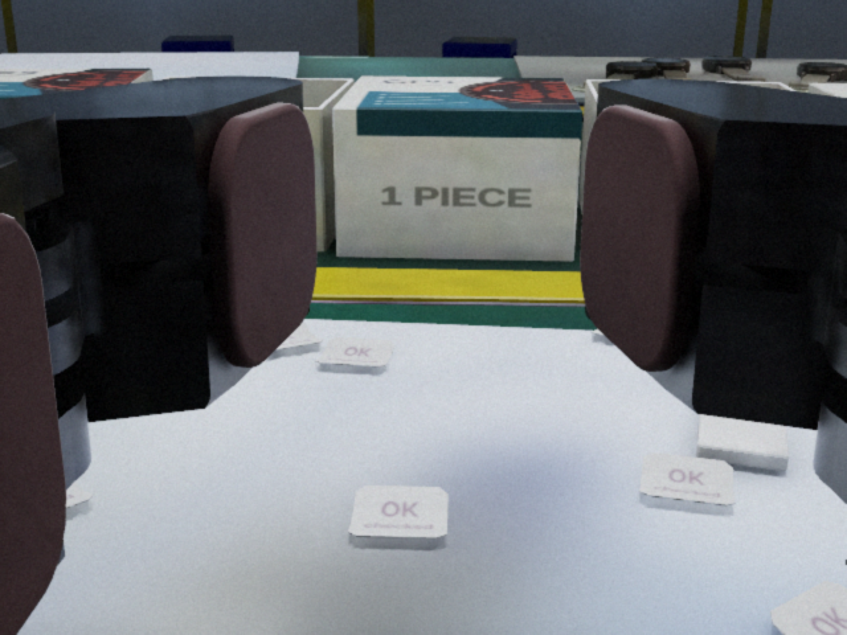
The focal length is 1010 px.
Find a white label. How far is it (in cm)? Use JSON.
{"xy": [712, 484], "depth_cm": 23.2}
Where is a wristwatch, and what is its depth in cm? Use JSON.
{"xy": [731, 62], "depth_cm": 93.3}
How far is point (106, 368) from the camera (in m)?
0.110
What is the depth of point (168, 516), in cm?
22.1
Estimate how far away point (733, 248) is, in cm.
10.8
